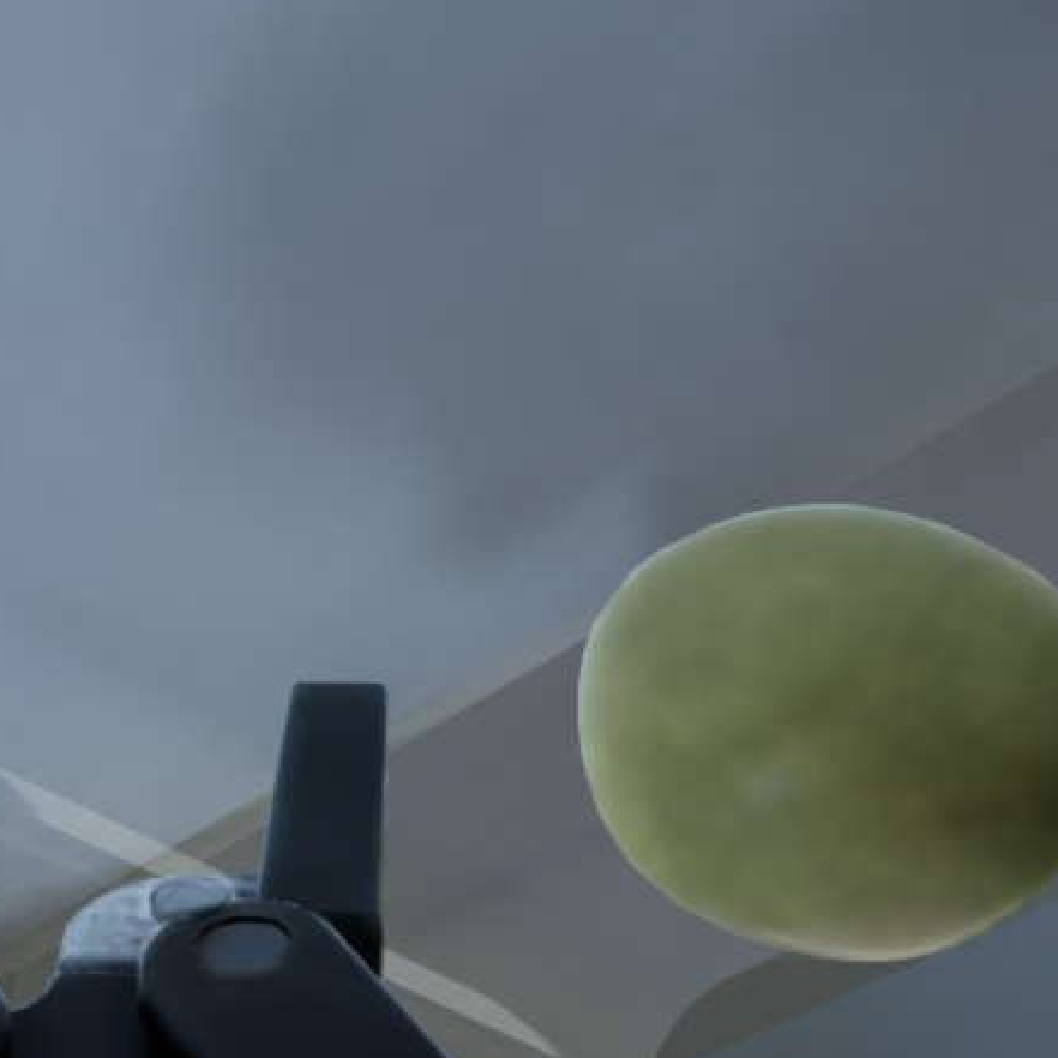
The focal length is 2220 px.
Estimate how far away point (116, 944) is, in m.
0.131
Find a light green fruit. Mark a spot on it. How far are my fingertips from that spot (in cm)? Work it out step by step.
Where the fingertips would meet: at (764, 786), depth ≈ 17.1 cm
Light green fruit: at (910, 696), depth ≈ 15.4 cm
Ahead = object depth - fingertip depth = 15.4 - 17.1 = -1.7 cm
Right of the fingertips ≈ 0.7 cm
Down from the fingertips ≈ -0.8 cm
Distance = sqrt(ahead^2 + right^2 + down^2) = sqrt((-1.7)^2 + 0.7^2 + (-0.8)^2) = 2.0 cm
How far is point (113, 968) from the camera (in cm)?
12.9
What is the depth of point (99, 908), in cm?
13.4
